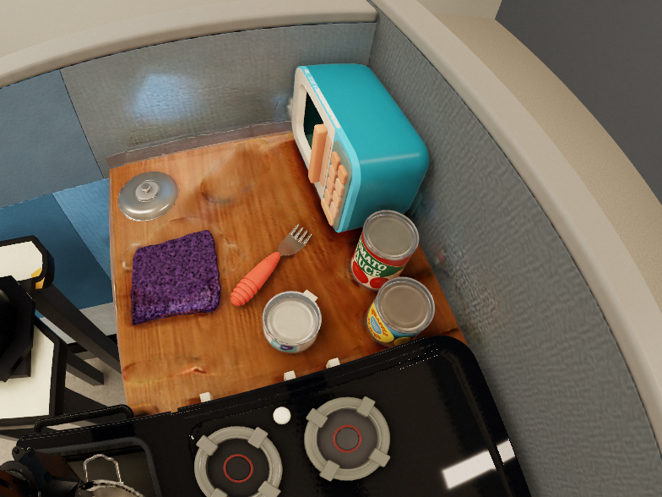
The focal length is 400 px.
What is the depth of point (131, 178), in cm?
55.7
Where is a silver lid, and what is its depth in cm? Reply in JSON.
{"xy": [145, 191], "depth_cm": 53.3}
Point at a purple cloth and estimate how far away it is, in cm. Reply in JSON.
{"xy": [181, 286], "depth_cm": 46.8}
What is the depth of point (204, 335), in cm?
44.5
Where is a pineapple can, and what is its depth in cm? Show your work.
Pixel: (397, 309)
Opposite edges: (372, 338), (424, 286)
Size in pixels = sqrt((424 - 372)**2 + (338 - 286)**2) = 74 px
True size ~ 8.7 cm
Distance from the camera = focal length * true size / size in pixels = 400 * 8.7 / 74 = 47.0 cm
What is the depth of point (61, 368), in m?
0.42
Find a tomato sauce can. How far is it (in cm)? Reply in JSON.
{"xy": [379, 235], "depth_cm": 44.6}
